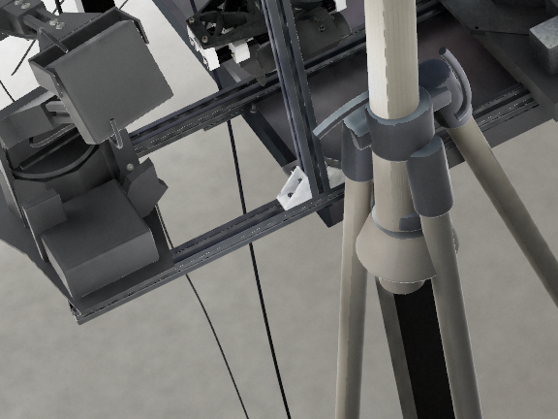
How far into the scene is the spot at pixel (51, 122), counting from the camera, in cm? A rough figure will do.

~186 cm

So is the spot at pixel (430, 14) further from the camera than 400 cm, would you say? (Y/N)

N

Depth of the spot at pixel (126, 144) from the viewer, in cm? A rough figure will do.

~204 cm

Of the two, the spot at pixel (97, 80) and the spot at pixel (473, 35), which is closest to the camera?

the spot at pixel (97, 80)

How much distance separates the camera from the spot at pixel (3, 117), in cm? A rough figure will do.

~191 cm

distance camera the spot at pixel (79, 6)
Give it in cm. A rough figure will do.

~318 cm

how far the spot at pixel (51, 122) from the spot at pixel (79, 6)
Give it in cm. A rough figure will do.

~134 cm

